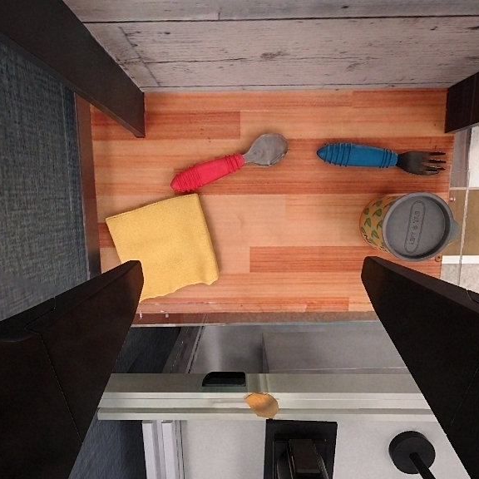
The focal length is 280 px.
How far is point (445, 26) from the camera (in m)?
0.19
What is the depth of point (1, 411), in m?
0.05
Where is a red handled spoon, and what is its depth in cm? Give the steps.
Location: (209, 171)
Edges: (174, 190), (286, 141)
Size in the image = sqrt((286 - 174)^2 + (190 - 141)^2) = 122 px
Actual size: about 13.2 cm
Depth = focal length * actual size / size in the image = 280 * 13.2 / 122 = 30.3 cm
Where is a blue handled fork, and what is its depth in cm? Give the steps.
Location: (363, 154)
Edges: (316, 151), (423, 162)
Size in the image = sqrt((423 - 316)^2 + (162 - 151)^2) = 108 px
Actual size: about 11.9 cm
Depth = focal length * actual size / size in the image = 280 * 11.9 / 108 = 30.9 cm
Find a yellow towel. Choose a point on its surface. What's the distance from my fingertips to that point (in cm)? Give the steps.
Where the fingertips would meet: at (253, 271), depth: about 11.1 cm
Yellow towel: at (177, 223), depth: about 31.0 cm
Ahead = object depth - fingertip depth = 31.0 - 11.1 = 19.9 cm
Right of the fingertips: about -7.2 cm
Down from the fingertips: about -3.0 cm
Total distance = sqrt(ahead^2 + right^2 + down^2) = sqrt(19.9^2 + (-7.2)^2 + (-3.0)^2) = 21.4 cm
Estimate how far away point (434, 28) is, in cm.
19.4
